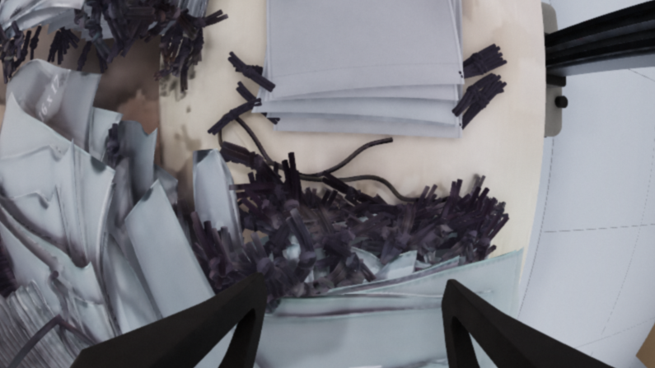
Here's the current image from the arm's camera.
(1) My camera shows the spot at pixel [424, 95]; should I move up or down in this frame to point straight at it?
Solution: Up.
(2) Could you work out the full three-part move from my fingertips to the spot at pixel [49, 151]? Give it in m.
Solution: Left by 0.182 m; up by 0.060 m; forward by 0.017 m.
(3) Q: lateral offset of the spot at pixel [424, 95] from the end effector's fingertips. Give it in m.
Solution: Right by 0.052 m.
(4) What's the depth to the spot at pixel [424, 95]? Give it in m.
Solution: 0.224 m.
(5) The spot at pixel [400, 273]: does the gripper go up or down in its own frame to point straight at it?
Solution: Down.
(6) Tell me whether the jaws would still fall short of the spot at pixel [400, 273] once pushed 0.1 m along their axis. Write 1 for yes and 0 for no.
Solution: 0
